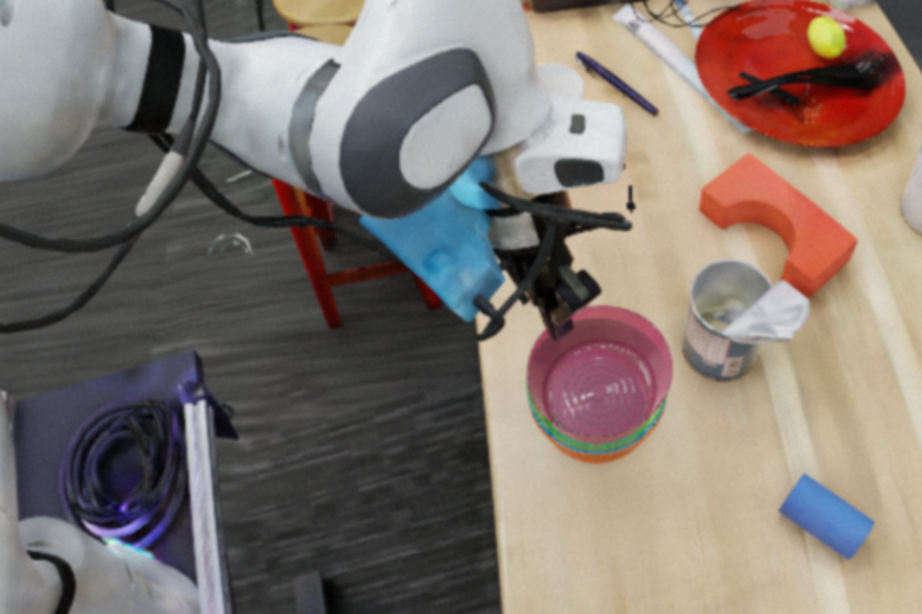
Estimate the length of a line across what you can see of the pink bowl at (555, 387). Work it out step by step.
Actual size ~ 11.9 cm
Edges: (549, 421), (650, 320)
Size in pixels = sqrt((650 - 549)**2 + (421 - 320)**2) = 143 px
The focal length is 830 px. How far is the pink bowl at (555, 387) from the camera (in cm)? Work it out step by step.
Distance = focal length * actual size / size in pixels = 830 * 11.9 / 143 = 69.1 cm
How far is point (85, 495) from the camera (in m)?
0.852
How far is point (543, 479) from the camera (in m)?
0.700
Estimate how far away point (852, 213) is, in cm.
76.9
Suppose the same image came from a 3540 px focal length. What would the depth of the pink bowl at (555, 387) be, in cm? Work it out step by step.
Distance = focal length * actual size / size in pixels = 3540 * 11.9 / 143 = 294.6 cm
